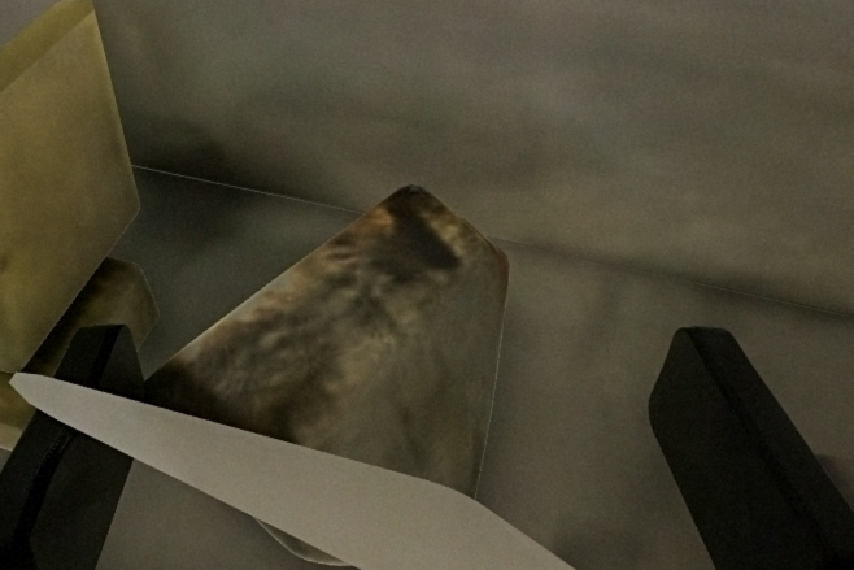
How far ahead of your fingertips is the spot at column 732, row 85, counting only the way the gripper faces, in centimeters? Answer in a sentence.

In the gripper's forward direction, the gap from the tips to the spot at column 732, row 85 measures 2.5 centimeters.

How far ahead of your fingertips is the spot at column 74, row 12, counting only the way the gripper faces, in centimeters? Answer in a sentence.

In the gripper's forward direction, the gap from the tips to the spot at column 74, row 12 measures 3.6 centimeters.

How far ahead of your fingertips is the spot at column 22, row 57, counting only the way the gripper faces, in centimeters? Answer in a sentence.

In the gripper's forward direction, the gap from the tips to the spot at column 22, row 57 measures 2.1 centimeters.

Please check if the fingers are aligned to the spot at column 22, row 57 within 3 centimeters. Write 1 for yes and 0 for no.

0

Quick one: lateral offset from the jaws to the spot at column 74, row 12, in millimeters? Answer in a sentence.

In the left-right direction, the spot at column 74, row 12 is displaced from the claw by 60 millimeters to the left.

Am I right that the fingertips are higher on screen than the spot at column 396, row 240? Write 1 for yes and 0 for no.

0.

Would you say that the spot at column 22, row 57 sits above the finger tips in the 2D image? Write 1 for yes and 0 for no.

1.

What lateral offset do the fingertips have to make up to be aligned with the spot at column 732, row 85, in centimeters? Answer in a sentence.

The off-center distance of the spot at column 732, row 85 from the gripper centerline is 6.3 centimeters to the right.

